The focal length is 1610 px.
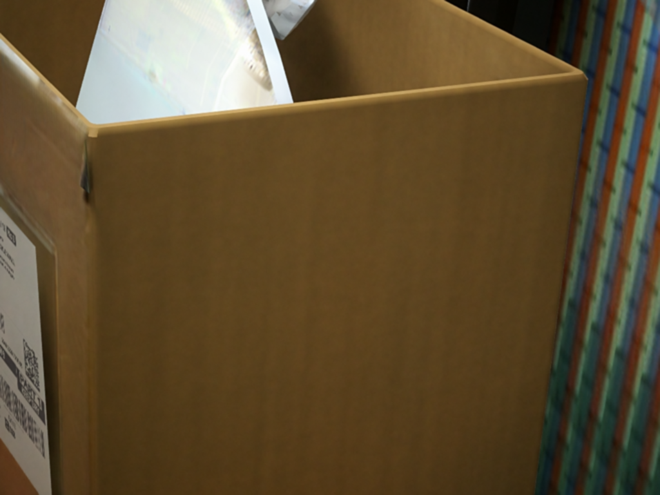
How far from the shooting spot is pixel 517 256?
2.791ft

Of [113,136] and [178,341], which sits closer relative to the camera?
[113,136]

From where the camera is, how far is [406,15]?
0.950m

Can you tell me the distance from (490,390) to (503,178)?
12.7 centimetres

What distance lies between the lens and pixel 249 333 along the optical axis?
0.791 metres

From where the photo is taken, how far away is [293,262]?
0.785 m

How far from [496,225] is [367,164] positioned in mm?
92

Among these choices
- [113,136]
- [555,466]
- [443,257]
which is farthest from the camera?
[555,466]

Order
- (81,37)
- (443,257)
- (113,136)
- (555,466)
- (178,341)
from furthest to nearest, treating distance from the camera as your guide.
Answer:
(555,466) → (81,37) → (443,257) → (178,341) → (113,136)

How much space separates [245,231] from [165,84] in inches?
7.16

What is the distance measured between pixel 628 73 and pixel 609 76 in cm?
2.7

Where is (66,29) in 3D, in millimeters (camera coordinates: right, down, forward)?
(-180, -149, 1100)

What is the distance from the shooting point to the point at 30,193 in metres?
0.797

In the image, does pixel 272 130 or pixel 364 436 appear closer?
pixel 272 130

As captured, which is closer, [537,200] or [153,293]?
[153,293]

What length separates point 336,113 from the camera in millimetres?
761

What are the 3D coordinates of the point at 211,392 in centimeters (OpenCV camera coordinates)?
(-5.8, 7.2, 79.5)

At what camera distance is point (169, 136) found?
2.379ft

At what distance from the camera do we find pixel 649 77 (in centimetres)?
110.3

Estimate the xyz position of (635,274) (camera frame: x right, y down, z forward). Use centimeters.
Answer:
(21.6, 1.9, 113.6)

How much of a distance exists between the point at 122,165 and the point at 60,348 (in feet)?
0.396

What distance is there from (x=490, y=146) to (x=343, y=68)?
230 millimetres

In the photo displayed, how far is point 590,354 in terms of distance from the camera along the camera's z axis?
47.55 inches
